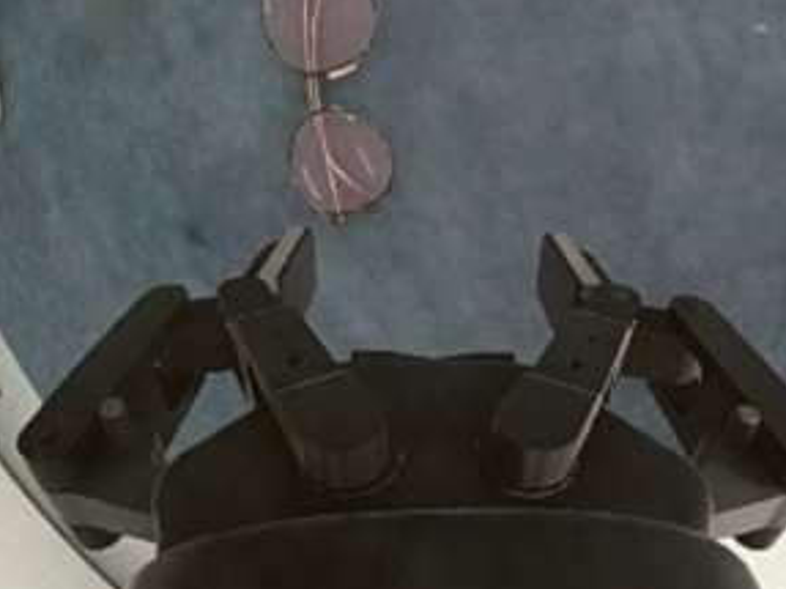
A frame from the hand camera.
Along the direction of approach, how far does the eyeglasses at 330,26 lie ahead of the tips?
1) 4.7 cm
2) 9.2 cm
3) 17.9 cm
2
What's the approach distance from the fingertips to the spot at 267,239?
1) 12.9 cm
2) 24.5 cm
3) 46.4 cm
1
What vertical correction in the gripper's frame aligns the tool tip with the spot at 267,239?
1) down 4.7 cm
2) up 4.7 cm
1
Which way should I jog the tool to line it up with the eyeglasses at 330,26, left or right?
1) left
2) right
1
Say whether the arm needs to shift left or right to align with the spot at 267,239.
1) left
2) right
1
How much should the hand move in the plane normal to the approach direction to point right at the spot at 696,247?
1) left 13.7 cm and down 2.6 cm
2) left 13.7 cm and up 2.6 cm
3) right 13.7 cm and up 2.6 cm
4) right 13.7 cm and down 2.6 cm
4
